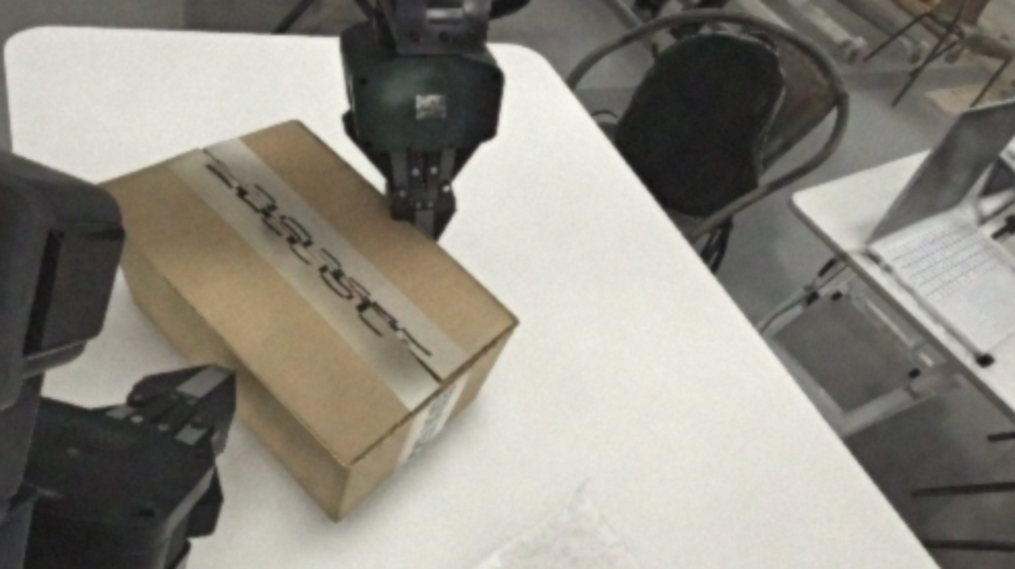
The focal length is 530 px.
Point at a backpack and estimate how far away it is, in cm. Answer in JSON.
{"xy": [730, 85], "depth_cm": 111.4}
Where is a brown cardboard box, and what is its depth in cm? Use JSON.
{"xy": [274, 288], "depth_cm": 29.2}
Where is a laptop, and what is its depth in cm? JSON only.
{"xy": [916, 257], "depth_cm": 90.6}
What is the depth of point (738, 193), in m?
1.210
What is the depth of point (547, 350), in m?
0.458
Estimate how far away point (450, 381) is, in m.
0.293
